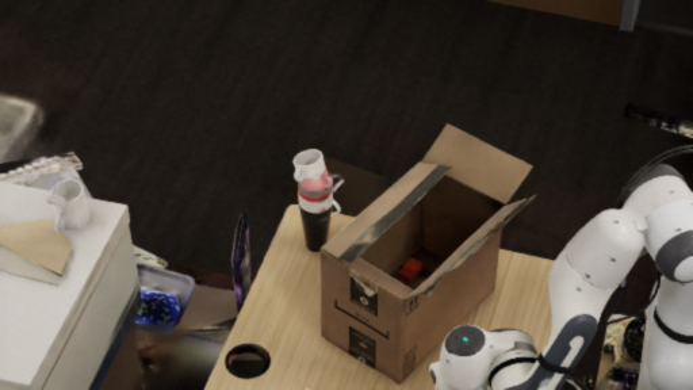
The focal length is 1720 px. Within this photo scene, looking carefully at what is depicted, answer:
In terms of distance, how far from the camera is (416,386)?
348.9 cm

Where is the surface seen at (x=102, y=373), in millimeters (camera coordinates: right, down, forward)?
(-518, 377, 3642)

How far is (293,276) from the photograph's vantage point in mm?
3698

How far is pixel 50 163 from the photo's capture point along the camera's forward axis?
4155mm

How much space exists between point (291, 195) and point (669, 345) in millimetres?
2091

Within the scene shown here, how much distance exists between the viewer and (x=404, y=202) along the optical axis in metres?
3.45

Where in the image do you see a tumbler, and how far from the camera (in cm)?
(320, 230), 368.9 cm

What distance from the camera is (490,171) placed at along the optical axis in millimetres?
3518

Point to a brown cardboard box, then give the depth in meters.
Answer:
(371,324), 3.431 meters

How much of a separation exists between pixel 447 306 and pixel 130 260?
697mm

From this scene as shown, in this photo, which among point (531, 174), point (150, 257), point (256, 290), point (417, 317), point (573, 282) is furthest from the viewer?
point (531, 174)

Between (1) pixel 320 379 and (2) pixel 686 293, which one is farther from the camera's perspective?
(1) pixel 320 379

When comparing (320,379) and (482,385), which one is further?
(320,379)

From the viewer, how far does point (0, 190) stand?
11.941ft

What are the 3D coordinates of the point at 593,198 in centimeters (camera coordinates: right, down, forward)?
(72.0, 1.0, 500.7)

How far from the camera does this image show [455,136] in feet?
11.71

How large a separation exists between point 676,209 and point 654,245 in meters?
0.07

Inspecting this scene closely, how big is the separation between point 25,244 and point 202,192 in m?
1.53

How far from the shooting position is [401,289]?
3.37 meters

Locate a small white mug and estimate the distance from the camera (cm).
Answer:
(313, 165), 357.1 cm
